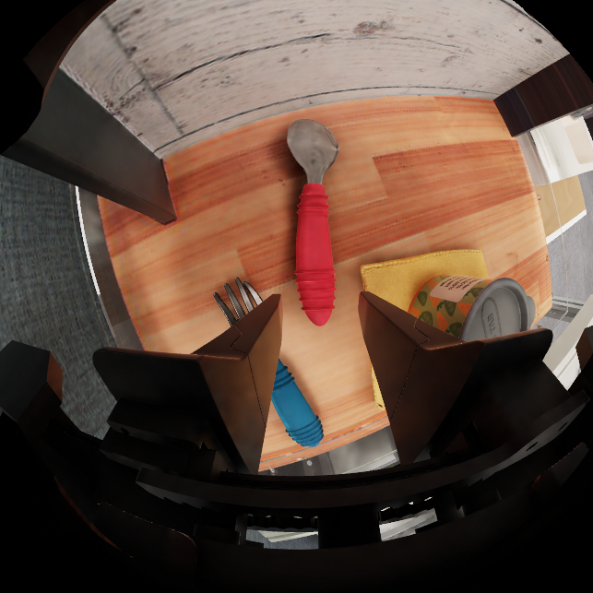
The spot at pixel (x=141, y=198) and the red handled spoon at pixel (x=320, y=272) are 4 inches apart.
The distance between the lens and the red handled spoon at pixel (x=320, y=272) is 5 inches.
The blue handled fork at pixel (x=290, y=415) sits 6 inches from the camera.
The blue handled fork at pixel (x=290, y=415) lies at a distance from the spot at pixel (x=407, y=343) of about 4 inches.
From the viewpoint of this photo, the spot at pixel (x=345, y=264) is 6 inches away.
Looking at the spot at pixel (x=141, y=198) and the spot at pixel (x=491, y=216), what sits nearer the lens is the spot at pixel (x=141, y=198).
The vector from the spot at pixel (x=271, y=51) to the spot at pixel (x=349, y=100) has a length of 3 inches.
